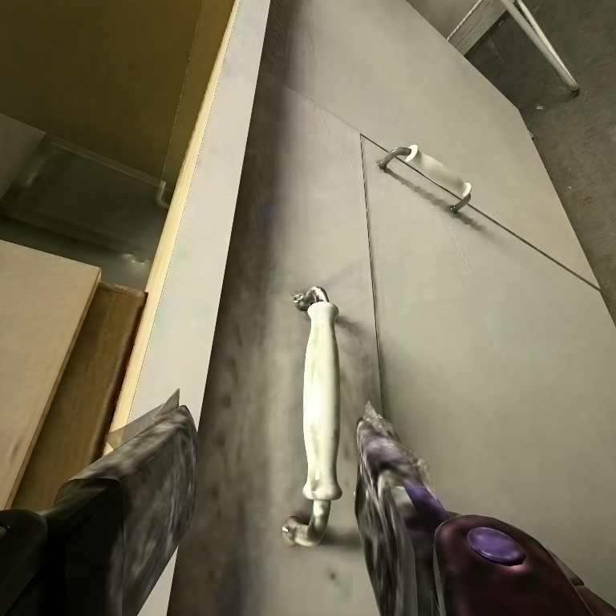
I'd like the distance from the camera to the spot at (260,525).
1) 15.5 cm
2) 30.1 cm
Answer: 1
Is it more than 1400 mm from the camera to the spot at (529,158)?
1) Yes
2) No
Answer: 2
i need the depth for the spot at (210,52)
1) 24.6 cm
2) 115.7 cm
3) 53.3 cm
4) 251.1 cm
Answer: 3
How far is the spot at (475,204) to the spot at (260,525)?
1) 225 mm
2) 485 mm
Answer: 2
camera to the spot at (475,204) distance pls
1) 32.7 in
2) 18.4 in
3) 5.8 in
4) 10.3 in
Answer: 2
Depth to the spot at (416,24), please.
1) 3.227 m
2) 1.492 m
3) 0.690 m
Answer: 3
